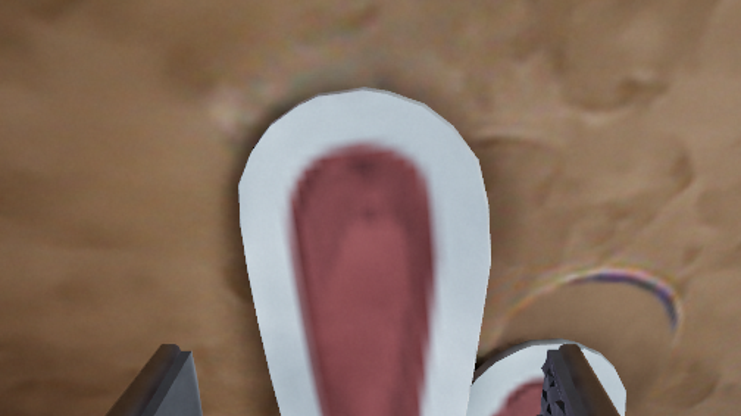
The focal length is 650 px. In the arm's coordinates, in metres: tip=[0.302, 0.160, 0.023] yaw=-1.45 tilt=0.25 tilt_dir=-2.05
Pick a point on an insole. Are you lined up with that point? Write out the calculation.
Insole: pixel (328, 253)
Spot straight below the gripper: (349, 314)
Gap right in the picture ≈ -0.003 m
Gap up in the picture ≈ 0.015 m
Picture right, in the arm's axes = (cos(yaw), sin(yaw)) = (cos(-1.45), sin(-1.45)) = (0.121, -0.993)
Picture up, in the arm's axes = (-sin(yaw), cos(yaw)) = (0.993, 0.121)
Move = gap right · picture right + gap up · picture up = -0.003 · (0.121, -0.993) + 0.015 · (0.993, 0.121) = (0.015, 0.005) m
New position = tip + move = (0.302, 0.160) + (0.015, 0.005) = (0.317, 0.165) m
Length of the move = √(0.015² + 0.005²) = 0.016 m
Lined up (within 0.02 m)? 0.016 < 0.02, so yes
